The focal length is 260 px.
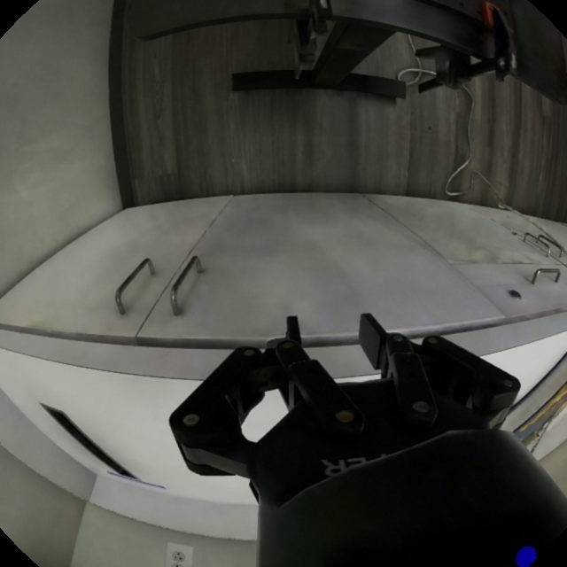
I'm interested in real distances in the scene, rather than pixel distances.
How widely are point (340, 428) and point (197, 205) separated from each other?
786 mm

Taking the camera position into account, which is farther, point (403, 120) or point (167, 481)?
point (403, 120)

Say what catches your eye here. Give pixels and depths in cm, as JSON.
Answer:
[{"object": "cabinet door", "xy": [468, 242], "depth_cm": 46.7}]

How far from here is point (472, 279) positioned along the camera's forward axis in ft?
1.09

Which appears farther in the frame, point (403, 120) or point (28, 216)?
point (403, 120)

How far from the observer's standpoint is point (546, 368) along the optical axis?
0.788 ft

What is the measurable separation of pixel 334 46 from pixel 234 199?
21.75 inches

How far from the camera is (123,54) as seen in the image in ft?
1.96

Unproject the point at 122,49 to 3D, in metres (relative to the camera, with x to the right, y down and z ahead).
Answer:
(-0.647, -0.942, 0.579)

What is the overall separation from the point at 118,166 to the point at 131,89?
0.34 m

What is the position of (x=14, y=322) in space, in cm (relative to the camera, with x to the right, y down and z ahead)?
(-43.0, 6.3, 24.7)

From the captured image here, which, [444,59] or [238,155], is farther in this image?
[238,155]

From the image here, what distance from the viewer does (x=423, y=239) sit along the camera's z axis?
0.47 m

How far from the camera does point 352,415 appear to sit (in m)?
0.07

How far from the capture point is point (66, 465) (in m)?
0.39

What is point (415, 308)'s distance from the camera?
272 mm

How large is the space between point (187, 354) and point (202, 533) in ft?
2.00

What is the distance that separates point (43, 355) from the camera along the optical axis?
202mm
